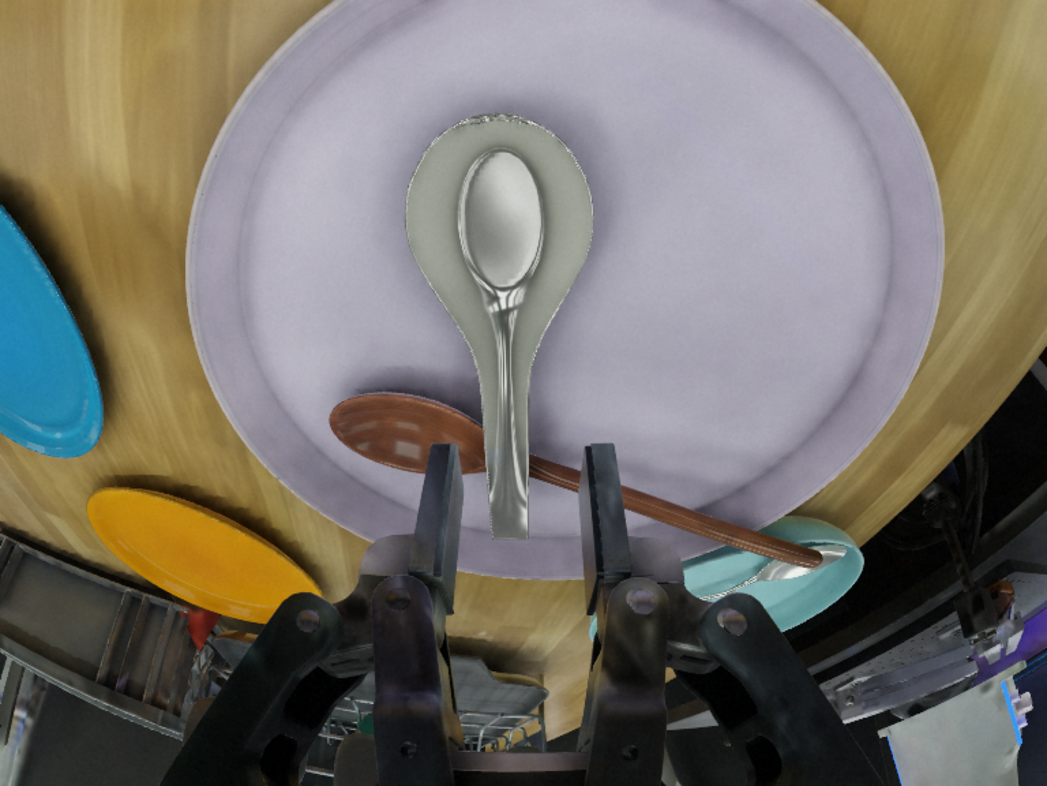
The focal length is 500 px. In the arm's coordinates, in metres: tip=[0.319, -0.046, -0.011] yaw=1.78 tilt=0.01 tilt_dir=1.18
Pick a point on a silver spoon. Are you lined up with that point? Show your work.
Silver spoon: at (522, 191)
Where the gripper would land: (520, 380)
Error right in the picture ~ 0.001 m
Error up in the picture ~ 0.058 m
Picture right, in the arm's axes = (cos(yaw), sin(yaw)) = (cos(1.78), sin(1.78)) = (-0.208, 0.978)
Picture up, in the arm's axes = (-sin(yaw), cos(yaw)) = (-0.978, -0.208)
Move = error right * picture right + error up * picture up = 0.001 * (-0.208, 0.978) + 0.058 * (-0.978, -0.208) = (-0.057, -0.011) m
Target = tip + move = (0.319, -0.046) + (-0.057, -0.011) = (0.262, -0.057) m
Distance to move = sqrt((-0.057)**2 + (-0.011)**2) = 0.058 m
Lined up (within 0.02 m)? 0.058 >= 0.02, so no
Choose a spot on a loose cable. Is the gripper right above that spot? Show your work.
Loose cable: at (976, 515)
Where the gripper would land: (520, 380)
Error right in the picture ~ 0.329 m
Error up in the picture ~ -0.128 m
Picture right, in the arm's axes = (cos(yaw), sin(yaw)) = (cos(1.78), sin(1.78)) = (-0.208, 0.978)
Picture up, in the arm's axes = (-sin(yaw), cos(yaw)) = (-0.978, -0.208)
Move = error right * picture right + error up * picture up = 0.329 * (-0.208, 0.978) + (-0.128) * (-0.978, -0.208) = (0.057, 0.348) m
Target = tip + move = (0.319, -0.046) + (0.057, 0.348) = (0.376, 0.302) m
Distance to move = sqrt(0.057**2 + 0.348**2) = 0.353 m
Lined up (within 0.02 m)? 0.353 >= 0.02, so no
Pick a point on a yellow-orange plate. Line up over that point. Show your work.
Yellow-orange plate: at (184, 550)
Where the gripper would land: (520, 380)
Error right in the picture ~ -0.226 m
Error up in the picture ~ -0.159 m
Picture right, in the arm's axes = (cos(yaw), sin(yaw)) = (cos(1.78), sin(1.78)) = (-0.208, 0.978)
Picture up, in the arm's axes = (-sin(yaw), cos(yaw)) = (-0.978, -0.208)
Move = error right * picture right + error up * picture up = -0.226 * (-0.208, 0.978) + (-0.159) * (-0.978, -0.208) = (0.203, -0.188) m
Target = tip + move = (0.319, -0.046) + (0.203, -0.188) = (0.522, -0.234) m
Distance to move = sqrt(0.203**2 + (-0.188)**2) = 0.277 m
Lined up before moving (within 0.02 m)? 0.277 >= 0.02, so no
